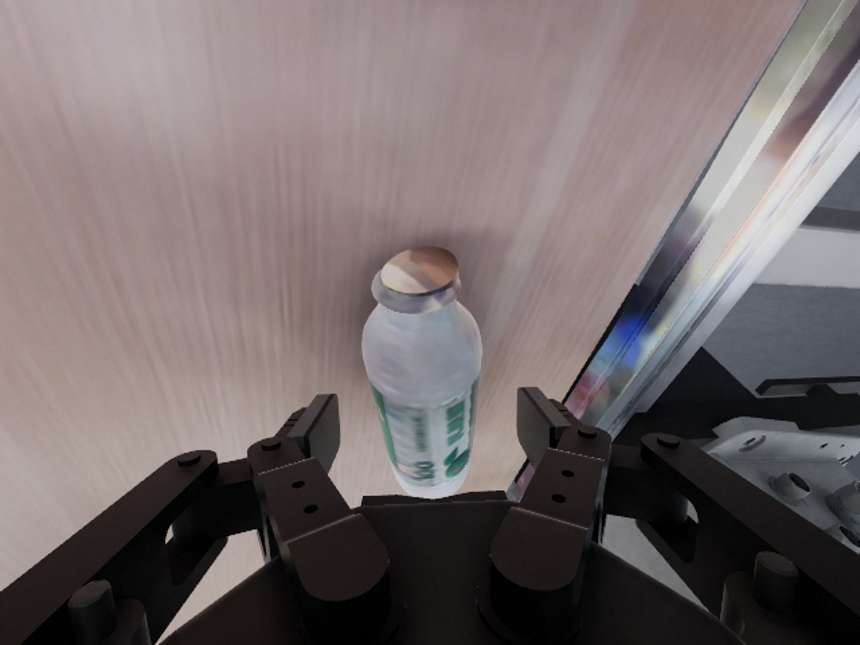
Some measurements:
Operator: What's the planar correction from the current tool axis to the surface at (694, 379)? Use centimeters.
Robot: It's 20.3 centimeters to the right and 3.3 centimeters down in the gripper's frame.
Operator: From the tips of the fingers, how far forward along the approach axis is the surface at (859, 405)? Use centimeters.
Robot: The surface at (859, 405): 11.2 centimeters.
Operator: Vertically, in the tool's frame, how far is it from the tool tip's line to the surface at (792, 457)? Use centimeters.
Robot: Around 7.4 centimeters down, I think.
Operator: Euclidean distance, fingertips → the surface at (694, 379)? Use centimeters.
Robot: roughly 24.4 centimeters
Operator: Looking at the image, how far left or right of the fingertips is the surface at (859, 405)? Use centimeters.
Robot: Something like 31.0 centimeters to the right.
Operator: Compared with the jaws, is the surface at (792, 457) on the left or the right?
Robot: Pretty sure it's right.
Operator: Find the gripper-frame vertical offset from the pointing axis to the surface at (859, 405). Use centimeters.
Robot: You'd move 4.6 centimeters down.
